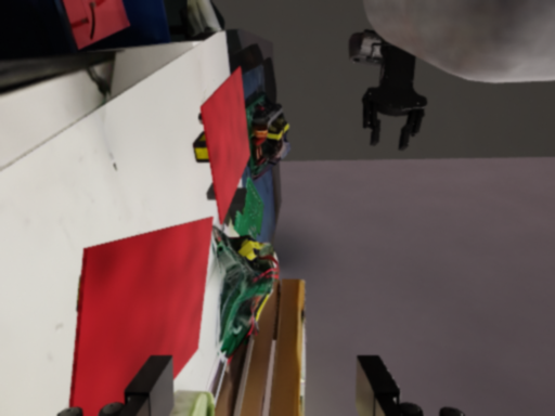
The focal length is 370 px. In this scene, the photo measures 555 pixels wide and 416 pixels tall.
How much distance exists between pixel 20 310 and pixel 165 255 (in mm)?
84

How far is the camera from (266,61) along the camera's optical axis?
100.6cm

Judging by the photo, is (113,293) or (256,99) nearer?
(113,293)

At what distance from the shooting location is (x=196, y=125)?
406 mm

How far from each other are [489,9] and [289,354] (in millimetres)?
542

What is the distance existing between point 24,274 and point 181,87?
244mm

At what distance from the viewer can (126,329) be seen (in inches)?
7.82

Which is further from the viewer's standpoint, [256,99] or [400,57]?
[256,99]

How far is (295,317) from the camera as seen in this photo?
2.020ft

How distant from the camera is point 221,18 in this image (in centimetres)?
97.3

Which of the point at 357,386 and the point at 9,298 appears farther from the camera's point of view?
the point at 9,298

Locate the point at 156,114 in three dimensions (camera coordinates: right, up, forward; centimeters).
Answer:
(-10.1, 7.8, 30.8)

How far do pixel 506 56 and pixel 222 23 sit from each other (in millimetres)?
976

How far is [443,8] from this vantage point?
117 mm

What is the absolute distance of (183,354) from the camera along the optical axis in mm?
302

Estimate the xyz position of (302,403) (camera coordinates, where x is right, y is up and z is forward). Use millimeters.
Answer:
(44, -340, 643)

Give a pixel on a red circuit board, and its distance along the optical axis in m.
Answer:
(228, 111), 0.412 m

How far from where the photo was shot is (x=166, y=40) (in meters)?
0.827
